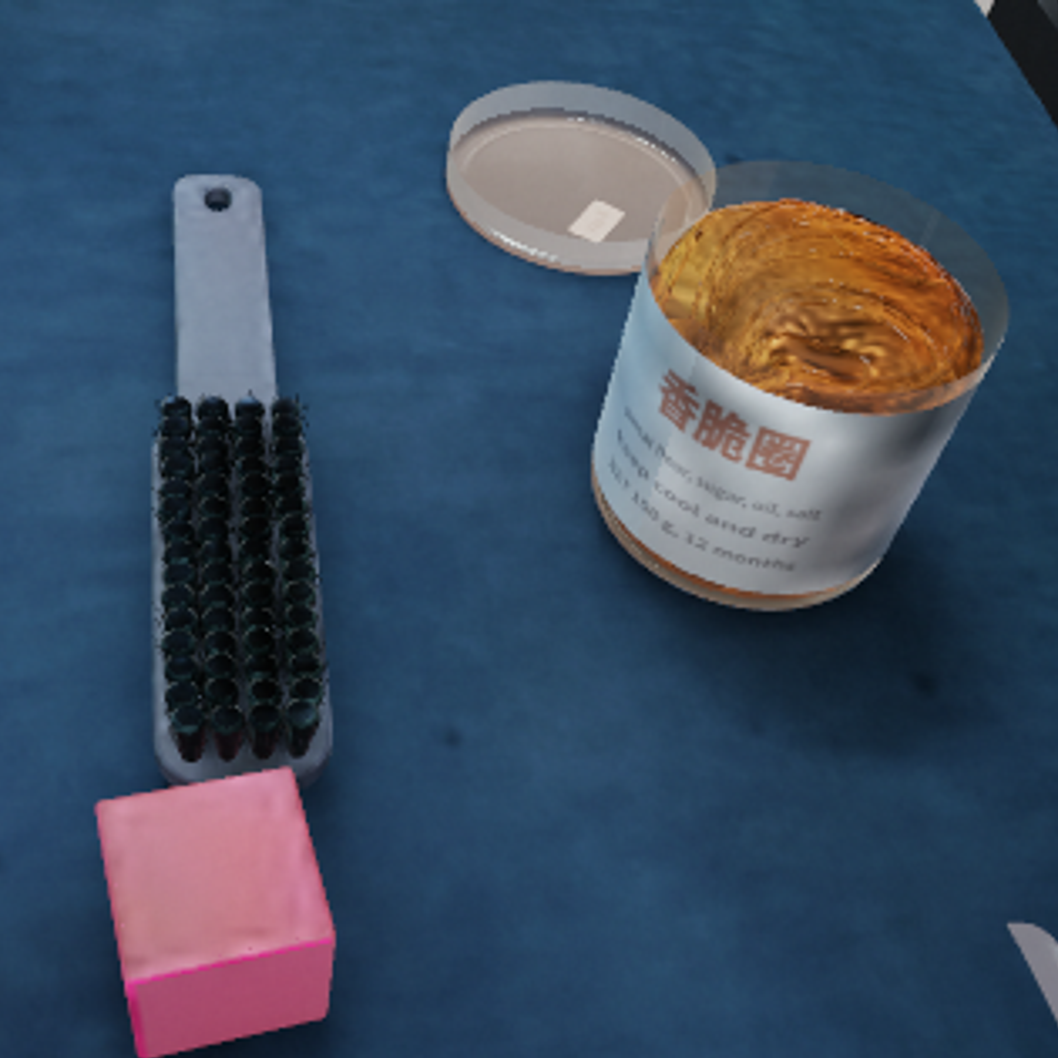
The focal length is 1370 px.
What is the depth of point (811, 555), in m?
0.32
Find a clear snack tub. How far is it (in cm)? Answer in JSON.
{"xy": [787, 381], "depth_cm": 27.8}
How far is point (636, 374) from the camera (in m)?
0.31
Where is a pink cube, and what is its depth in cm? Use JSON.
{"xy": [199, 979], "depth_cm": 23.1}
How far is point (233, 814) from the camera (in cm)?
24.5
